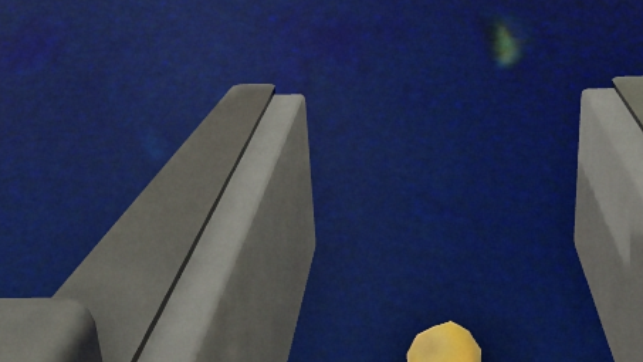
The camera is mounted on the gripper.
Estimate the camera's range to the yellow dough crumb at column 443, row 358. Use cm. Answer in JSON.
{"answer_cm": 10}

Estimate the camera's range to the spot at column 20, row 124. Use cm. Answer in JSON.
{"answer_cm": 14}

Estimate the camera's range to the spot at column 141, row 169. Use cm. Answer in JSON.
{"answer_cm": 13}

